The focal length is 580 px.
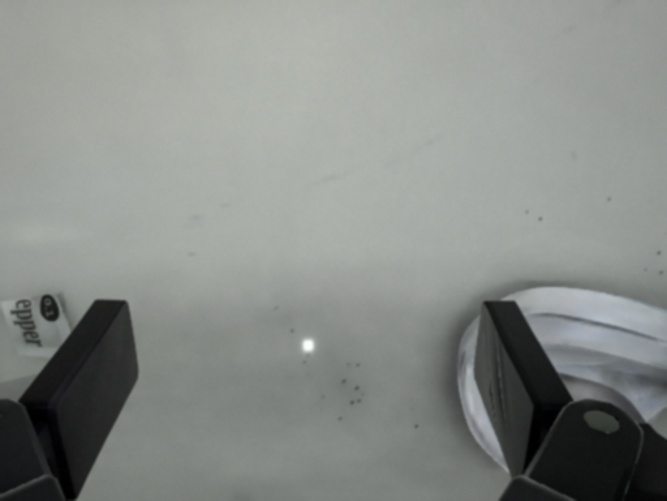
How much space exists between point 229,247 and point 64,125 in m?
0.067

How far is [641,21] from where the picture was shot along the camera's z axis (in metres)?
0.179

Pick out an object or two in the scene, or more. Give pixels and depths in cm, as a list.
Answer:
- small white packet (42, 321): 21.5 cm

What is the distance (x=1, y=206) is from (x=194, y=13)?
0.095 m

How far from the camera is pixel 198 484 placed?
252mm

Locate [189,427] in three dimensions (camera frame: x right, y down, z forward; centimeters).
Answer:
(-6.0, 7.3, 24.0)

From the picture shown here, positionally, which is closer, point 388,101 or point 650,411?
point 388,101

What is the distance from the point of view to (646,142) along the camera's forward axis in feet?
0.637

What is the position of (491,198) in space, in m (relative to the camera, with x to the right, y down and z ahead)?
(0.055, -0.018, 0.201)

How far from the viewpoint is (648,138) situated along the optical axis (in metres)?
0.194

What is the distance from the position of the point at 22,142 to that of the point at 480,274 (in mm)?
165

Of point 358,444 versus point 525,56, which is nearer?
point 525,56

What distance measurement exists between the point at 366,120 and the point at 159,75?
0.068 metres

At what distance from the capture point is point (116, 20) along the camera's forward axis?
0.177m

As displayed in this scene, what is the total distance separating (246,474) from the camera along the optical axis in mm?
250

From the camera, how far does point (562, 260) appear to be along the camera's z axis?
0.211 m

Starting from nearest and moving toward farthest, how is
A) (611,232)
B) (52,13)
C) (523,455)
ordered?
(523,455) < (52,13) < (611,232)

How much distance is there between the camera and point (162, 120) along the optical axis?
0.189 meters
